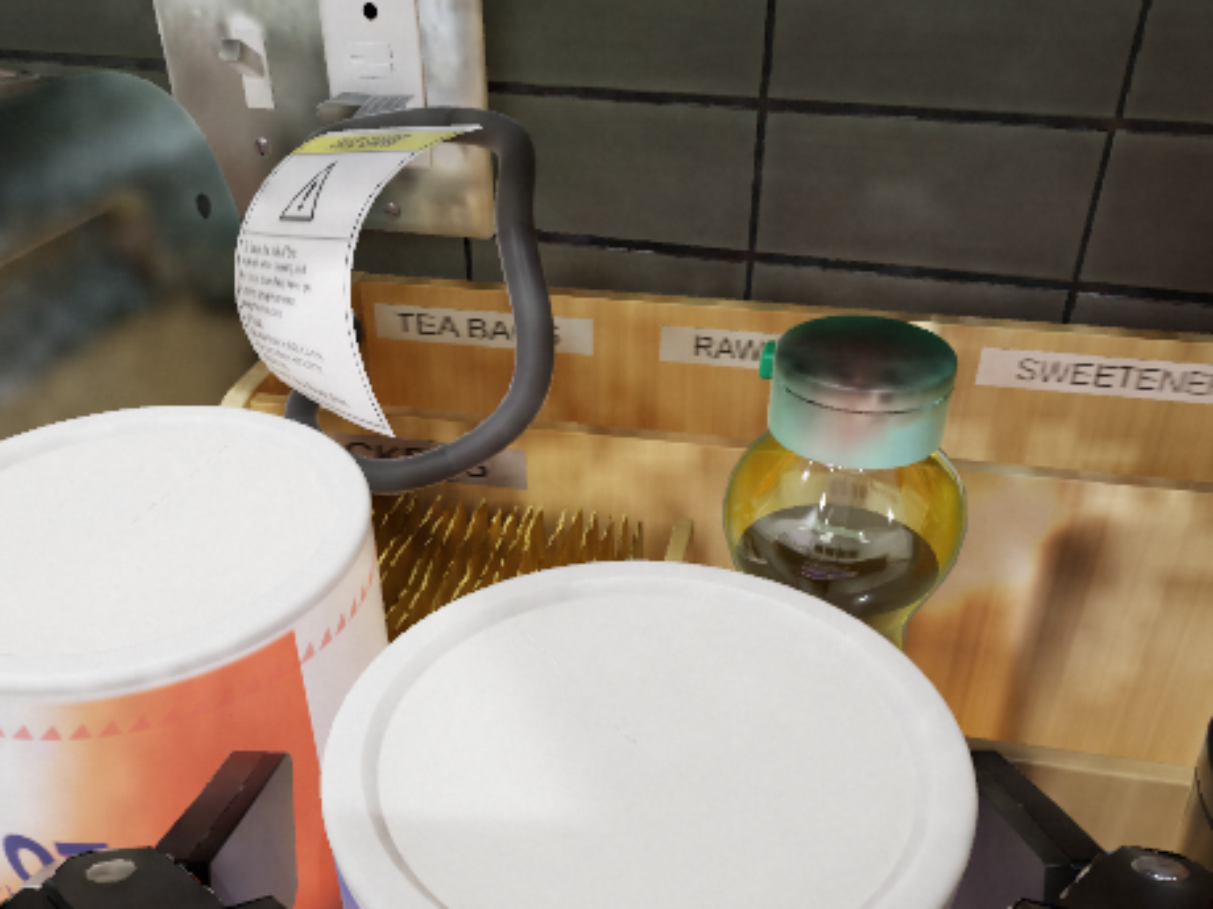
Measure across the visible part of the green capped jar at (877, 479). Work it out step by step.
Real size ≈ 4.8 cm
Opposite edges: (746, 445), (967, 503)
Size in the image = √((967 - 746)² + (503 - 445)²) = 228 px
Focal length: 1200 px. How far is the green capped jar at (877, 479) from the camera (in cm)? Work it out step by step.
Depth = focal length · real size / size in the image = 1200 · 4.8 / 228 = 25.3 cm
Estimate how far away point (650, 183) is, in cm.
38.7
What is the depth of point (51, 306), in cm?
30.7
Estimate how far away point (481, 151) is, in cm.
38.4
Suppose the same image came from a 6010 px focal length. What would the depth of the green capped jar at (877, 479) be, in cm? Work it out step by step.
Depth = focal length · real size / size in the image = 6010 · 4.8 / 228 = 126.5 cm
